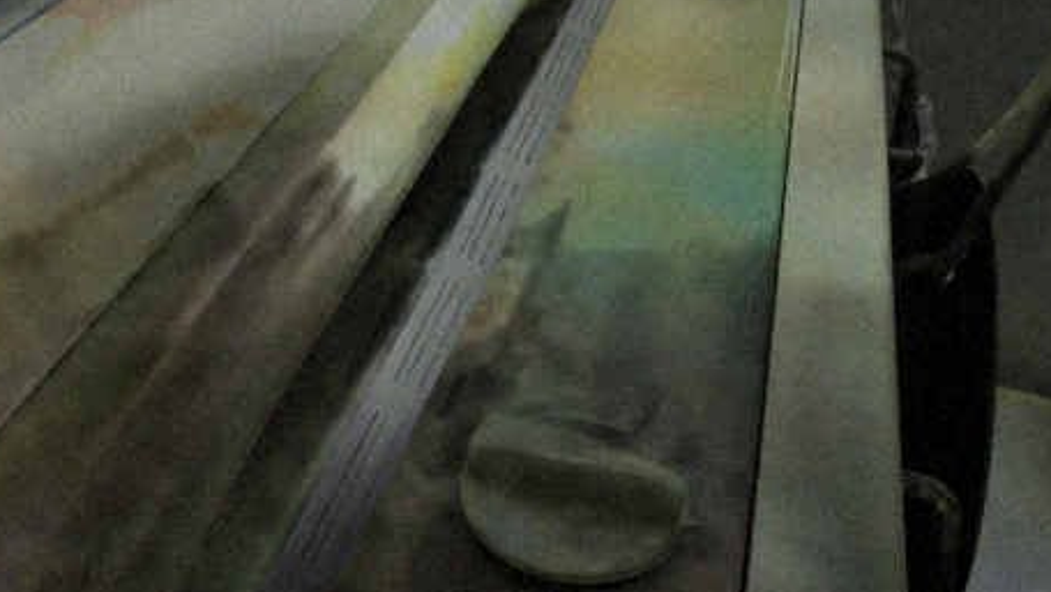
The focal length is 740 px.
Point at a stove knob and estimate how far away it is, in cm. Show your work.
Position in the image: (632, 496)
Edges: (463, 466), (679, 538)
Apparent size = sqrt((679 - 463)**2 + (538 - 466)**2) = 228 px
True size ~ 5.3 cm
Depth = focal length * true size / apparent size = 740 * 5.3 / 228 = 17.2 cm
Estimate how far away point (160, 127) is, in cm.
42.0
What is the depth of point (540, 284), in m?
0.25
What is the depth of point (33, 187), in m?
0.41
